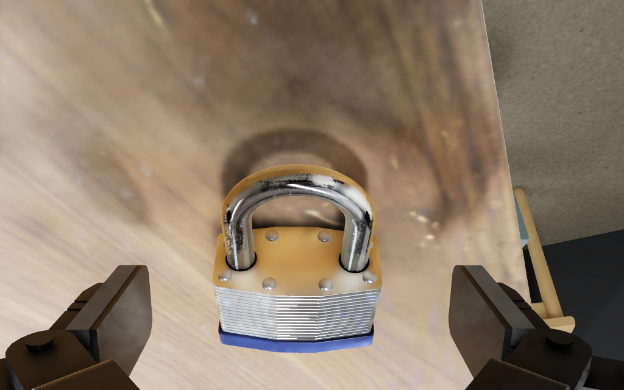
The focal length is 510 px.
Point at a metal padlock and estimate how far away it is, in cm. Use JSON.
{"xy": [284, 287], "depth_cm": 14.7}
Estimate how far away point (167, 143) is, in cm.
13.3
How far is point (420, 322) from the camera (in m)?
0.217
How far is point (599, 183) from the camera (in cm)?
149.7
